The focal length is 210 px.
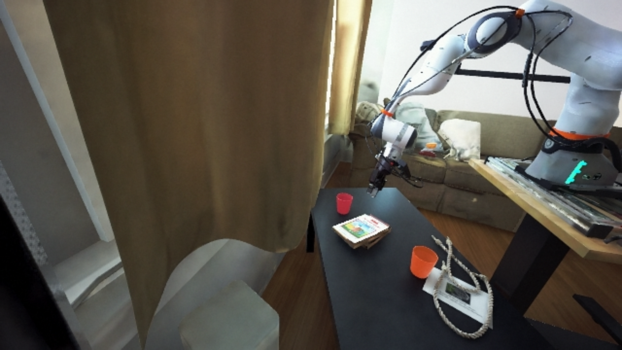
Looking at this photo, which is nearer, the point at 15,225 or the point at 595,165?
the point at 15,225

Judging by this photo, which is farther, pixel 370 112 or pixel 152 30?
pixel 370 112

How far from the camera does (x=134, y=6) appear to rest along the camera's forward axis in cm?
25.5

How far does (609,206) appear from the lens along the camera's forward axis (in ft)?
2.156

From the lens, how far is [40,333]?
105mm

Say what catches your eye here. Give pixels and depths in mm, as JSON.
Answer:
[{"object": "white book", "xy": [361, 227], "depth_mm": 896}, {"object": "orange cup", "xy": [418, 263], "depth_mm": 702}, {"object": "white paper sheet", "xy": [469, 304], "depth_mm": 645}]

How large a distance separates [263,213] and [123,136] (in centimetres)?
24.9

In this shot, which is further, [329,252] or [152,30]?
[329,252]

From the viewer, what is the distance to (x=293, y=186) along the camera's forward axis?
0.386m

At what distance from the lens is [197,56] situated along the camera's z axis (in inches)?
13.41

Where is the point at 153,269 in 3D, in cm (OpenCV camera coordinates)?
(-22.1, 13.3, 30.1)

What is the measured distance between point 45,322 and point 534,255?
118.0 cm

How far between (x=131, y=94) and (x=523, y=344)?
3.197 ft

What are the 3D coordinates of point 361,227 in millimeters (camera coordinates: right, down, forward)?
(210, 218, 903)

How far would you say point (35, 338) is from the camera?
97mm

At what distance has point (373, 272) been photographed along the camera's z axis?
2.427 feet

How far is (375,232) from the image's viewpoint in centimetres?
85.6

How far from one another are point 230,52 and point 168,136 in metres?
0.166
